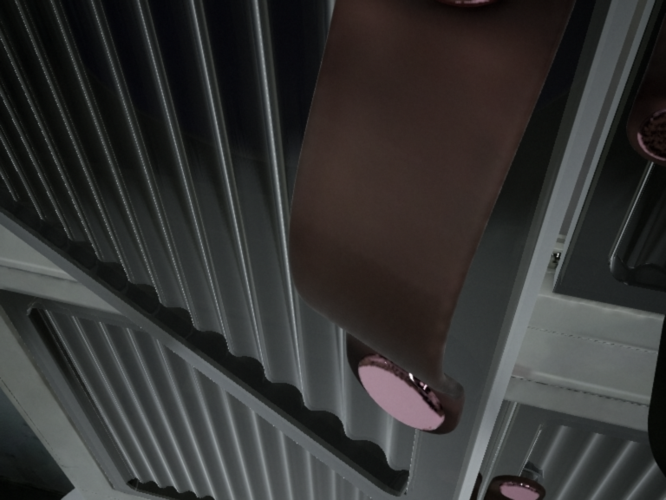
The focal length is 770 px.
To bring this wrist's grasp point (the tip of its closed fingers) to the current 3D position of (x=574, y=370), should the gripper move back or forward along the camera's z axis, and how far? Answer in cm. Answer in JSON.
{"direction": "forward", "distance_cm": 12.3}

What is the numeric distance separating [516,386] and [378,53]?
7.64 inches

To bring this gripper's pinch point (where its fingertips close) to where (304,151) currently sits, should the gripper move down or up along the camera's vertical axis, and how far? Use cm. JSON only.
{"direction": "up", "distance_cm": 1.8}

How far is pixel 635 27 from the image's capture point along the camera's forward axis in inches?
13.15

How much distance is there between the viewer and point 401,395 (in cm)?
11.3

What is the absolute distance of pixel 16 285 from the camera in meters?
0.278

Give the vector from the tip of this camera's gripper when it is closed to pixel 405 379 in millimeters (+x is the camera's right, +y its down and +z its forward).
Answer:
(14, 10, 5)

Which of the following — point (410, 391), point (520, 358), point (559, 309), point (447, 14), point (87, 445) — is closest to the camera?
point (447, 14)

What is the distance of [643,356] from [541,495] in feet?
0.343

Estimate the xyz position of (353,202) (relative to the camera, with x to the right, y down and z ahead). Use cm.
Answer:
(0.2, -0.4, 7.3)

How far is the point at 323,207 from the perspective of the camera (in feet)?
0.246

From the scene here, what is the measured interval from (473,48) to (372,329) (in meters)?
0.032

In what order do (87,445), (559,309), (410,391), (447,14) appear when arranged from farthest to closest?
(87,445)
(559,309)
(410,391)
(447,14)

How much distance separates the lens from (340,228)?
75 mm

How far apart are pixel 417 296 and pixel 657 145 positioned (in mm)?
100

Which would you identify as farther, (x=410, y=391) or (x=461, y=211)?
(x=410, y=391)

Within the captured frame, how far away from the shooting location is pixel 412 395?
0.365 ft

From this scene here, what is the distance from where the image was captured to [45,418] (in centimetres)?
38.1

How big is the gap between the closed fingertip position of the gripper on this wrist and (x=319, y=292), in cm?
2.2

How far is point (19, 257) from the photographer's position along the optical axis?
0.261m

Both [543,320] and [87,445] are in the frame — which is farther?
[87,445]

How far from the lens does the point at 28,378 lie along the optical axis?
13.58 inches

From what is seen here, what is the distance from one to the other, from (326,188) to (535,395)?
0.190 m

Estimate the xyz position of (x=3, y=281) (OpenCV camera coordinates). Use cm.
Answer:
(-11.9, 1.1, 27.8)

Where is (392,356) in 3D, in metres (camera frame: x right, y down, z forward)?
(0.007, 0.012, 0.085)

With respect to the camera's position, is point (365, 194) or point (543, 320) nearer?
point (365, 194)
